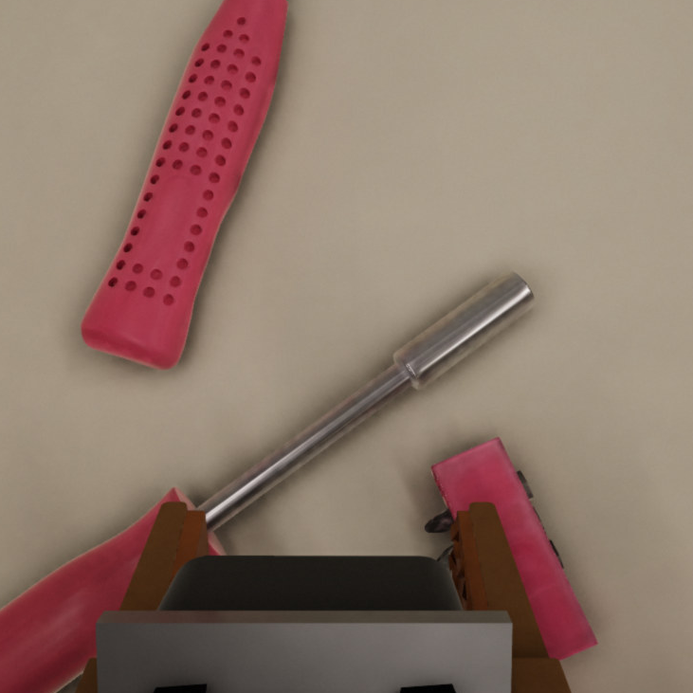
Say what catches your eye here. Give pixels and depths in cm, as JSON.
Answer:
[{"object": "pink hammer", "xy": [173, 211], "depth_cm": 20.2}]

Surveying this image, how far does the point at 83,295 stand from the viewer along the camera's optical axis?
0.215 meters

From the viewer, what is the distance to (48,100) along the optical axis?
23.1 centimetres

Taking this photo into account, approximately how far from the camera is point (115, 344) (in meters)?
0.193

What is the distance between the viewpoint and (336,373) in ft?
0.664

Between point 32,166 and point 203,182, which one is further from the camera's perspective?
point 32,166

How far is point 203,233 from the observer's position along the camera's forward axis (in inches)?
8.00

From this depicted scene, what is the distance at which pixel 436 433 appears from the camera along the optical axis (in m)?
0.196

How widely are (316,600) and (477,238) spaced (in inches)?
6.10

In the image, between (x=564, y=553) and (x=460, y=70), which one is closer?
(x=564, y=553)

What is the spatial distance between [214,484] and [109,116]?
10.3 cm

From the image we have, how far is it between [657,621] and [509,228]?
3.69 inches

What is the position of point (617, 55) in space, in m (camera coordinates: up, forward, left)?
(0.073, 0.217, -0.068)

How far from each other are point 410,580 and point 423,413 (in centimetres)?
13.1

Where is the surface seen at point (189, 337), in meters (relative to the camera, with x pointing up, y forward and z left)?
(0.002, 0.209, 0.038)

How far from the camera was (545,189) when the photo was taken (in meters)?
0.209

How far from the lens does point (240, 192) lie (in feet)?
0.715
